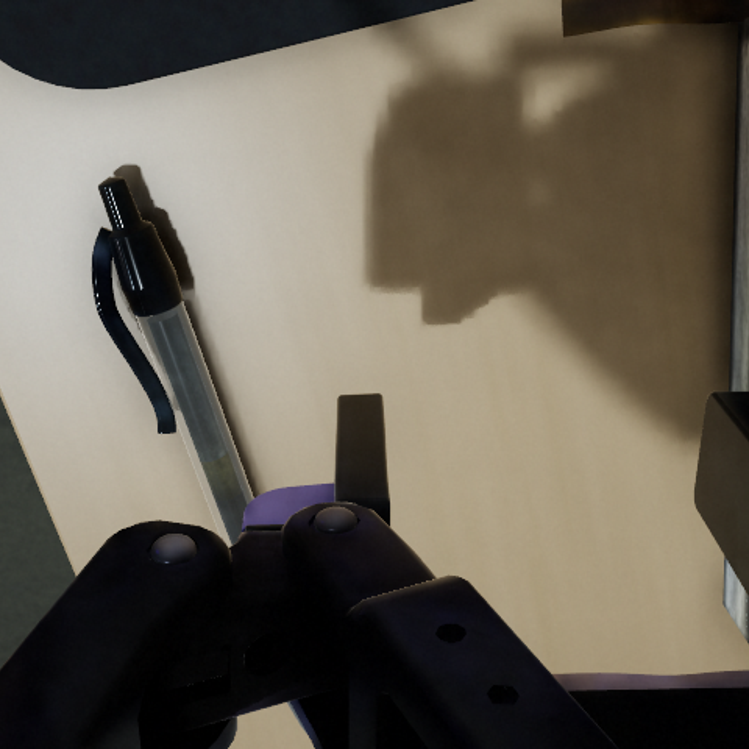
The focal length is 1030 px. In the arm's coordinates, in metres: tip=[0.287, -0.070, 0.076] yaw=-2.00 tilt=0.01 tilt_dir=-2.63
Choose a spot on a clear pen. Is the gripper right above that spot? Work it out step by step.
Clear pen: at (219, 478)
Spot straight below the gripper: (496, 331)
Gap right in the picture: about -0.059 m
Gap up in the picture: about -0.029 m
Picture right, in the arm's axes = (cos(yaw), sin(yaw)) = (cos(-2.00), sin(-2.00)) = (-0.416, -0.909)
Picture up, in the arm's axes = (-sin(yaw), cos(yaw)) = (0.909, -0.416)
Move = gap right * picture right + gap up * picture up = -0.059 * (-0.416, -0.909) + (-0.029) * (0.909, -0.416) = (-0.002, 0.066) m
New position = tip + move = (0.287, -0.070) + (-0.002, 0.066) = (0.285, -0.004) m
Distance to move = sqrt((-0.002)^2 + 0.066^2) = 0.066 m
Lined up (within 0.02 m)? 0.066 >= 0.02, so no
